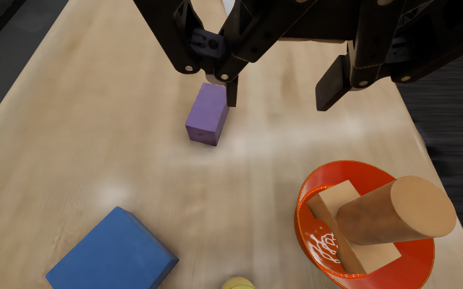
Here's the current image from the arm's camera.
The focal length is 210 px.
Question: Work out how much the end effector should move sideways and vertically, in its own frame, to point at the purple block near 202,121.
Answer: left by 6.6 cm, up by 1.9 cm

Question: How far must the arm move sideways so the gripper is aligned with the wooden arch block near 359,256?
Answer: right by 7.9 cm

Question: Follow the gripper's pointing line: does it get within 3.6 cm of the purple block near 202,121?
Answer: no

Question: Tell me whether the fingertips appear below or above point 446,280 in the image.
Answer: above

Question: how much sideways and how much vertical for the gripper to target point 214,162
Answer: left by 5.4 cm, down by 2.6 cm

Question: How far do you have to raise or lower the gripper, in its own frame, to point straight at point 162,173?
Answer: down by 4.0 cm

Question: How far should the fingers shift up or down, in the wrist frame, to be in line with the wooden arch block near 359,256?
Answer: down by 12.1 cm

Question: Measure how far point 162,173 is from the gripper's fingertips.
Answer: 16.8 cm

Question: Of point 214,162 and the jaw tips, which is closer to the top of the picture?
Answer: the jaw tips

